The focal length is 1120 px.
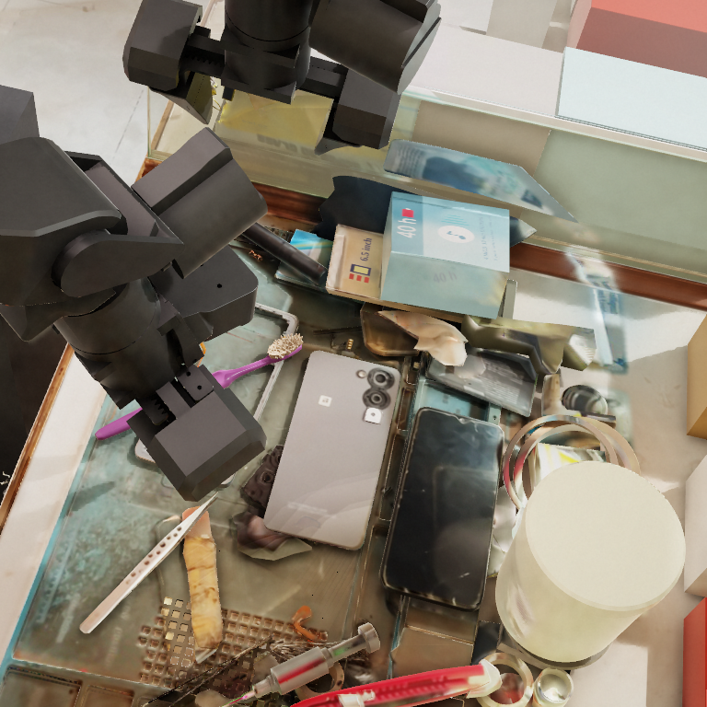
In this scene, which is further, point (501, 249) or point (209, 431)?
point (501, 249)

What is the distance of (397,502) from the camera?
2.621ft

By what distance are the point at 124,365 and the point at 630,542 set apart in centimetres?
31.4

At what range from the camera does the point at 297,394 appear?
33.91 inches

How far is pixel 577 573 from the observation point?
65.2cm

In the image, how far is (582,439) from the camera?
2.794 ft

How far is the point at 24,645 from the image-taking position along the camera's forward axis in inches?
28.62

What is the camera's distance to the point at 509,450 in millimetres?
826

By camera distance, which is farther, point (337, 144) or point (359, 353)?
point (359, 353)

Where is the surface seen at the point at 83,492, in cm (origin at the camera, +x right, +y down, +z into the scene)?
(-19.1, 9.8, 79.3)

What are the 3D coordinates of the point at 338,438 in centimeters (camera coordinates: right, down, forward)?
(-1.1, 6.3, 83.5)

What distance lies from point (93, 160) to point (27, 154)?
63 mm

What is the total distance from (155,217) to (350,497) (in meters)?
0.304

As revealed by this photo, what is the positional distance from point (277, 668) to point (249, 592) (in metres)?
0.073

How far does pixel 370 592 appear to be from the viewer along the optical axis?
2.549 ft

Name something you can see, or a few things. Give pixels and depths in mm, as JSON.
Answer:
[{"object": "light blue box", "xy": [459, 267], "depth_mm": 841}, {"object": "steel tweezers", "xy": [174, 537], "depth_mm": 770}, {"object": "grey phone back cover", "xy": [319, 483], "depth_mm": 811}, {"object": "taped blade", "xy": [209, 595], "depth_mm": 756}, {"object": "black phone", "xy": [458, 543], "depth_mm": 785}]

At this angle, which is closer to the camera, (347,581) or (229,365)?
(347,581)

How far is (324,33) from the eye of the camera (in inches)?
25.61
